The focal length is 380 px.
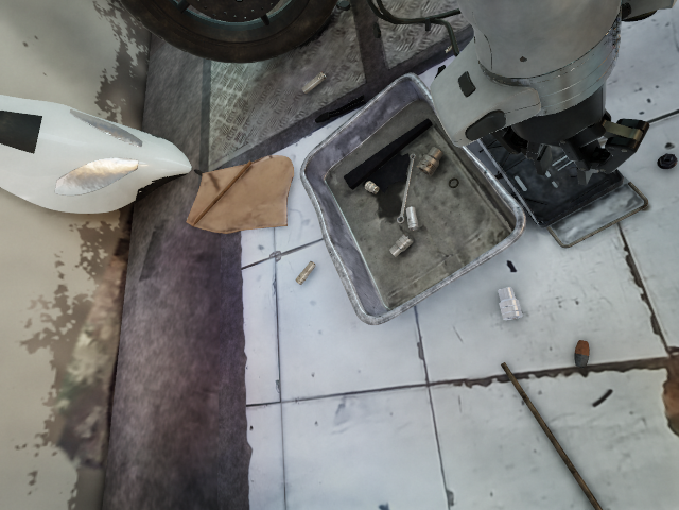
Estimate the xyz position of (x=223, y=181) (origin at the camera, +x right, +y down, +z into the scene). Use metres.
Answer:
(-0.304, -0.193, 0.991)

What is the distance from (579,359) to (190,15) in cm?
101.6

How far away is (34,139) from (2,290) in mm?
385

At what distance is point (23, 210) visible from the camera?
99.1cm

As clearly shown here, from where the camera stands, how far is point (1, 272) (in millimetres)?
916

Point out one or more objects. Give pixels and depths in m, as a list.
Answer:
- black tyre [272,44]: 0.934 m
- grey flat plate [603,215]: 0.512 m
- black tapered strip [361,171]: 0.742 m
- blue-grey tray [468,240]: 0.606 m
- long rusty rod [591,497]: 0.442 m
- stained metal socket [428,159]: 0.648 m

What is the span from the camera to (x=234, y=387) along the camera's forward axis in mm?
809

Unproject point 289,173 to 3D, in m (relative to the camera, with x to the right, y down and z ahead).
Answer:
(-0.116, -0.186, 0.870)

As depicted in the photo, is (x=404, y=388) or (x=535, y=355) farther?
(x=404, y=388)

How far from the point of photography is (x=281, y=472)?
69.4 cm

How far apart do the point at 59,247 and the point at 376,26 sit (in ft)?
3.452

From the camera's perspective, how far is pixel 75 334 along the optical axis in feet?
3.325

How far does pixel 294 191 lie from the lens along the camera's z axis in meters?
0.856

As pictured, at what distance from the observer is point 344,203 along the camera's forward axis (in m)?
0.765

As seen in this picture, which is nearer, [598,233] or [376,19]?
[598,233]

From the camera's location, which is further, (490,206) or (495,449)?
(490,206)

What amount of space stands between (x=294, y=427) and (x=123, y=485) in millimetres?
560

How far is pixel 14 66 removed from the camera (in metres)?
1.067
